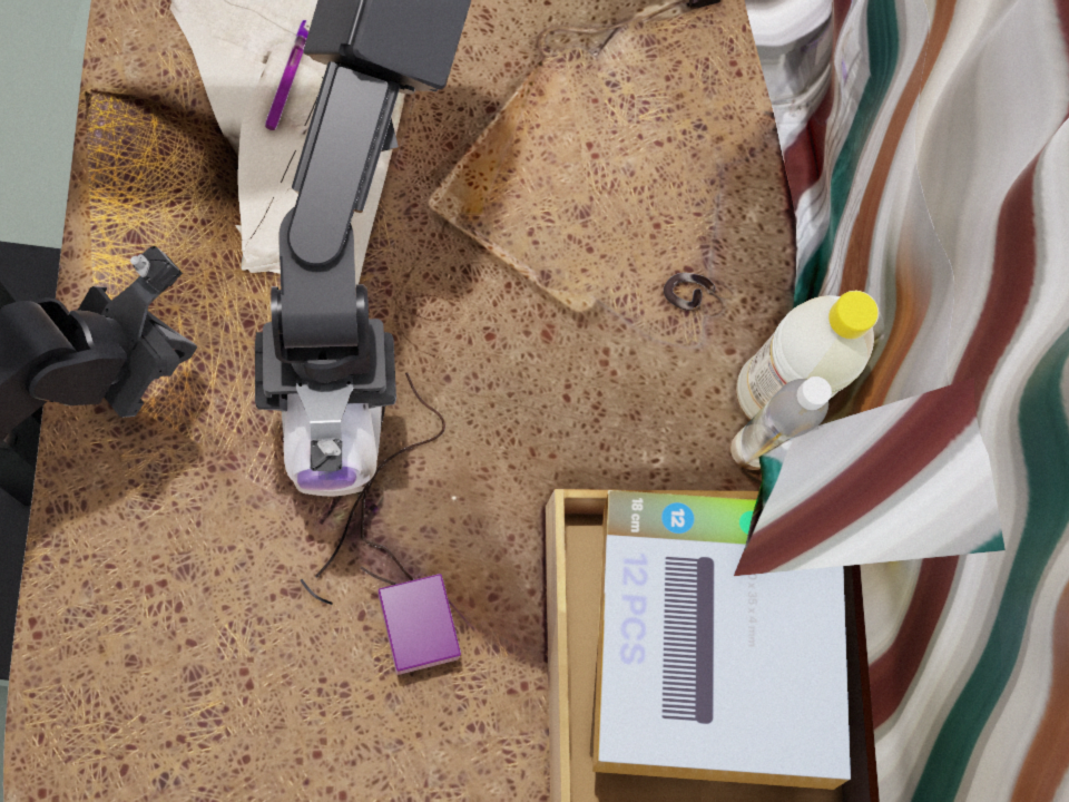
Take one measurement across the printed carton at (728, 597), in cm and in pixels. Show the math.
Real span ~ 25.6 cm
Opposite edges: (721, 780), (733, 498)
Span in pixels = sqrt((733 - 721)**2 + (780 - 498)**2) = 282 px
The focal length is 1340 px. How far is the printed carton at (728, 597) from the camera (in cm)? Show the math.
Depth = focal length * real span / span in pixels = 1340 * 25.6 / 282 = 121.6 cm
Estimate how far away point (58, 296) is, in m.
1.37
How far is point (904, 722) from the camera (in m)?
1.26
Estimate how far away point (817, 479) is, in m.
1.18
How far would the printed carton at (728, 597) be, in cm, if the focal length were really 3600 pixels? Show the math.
Depth = focal length * real span / span in pixels = 3600 * 25.6 / 282 = 326.8 cm
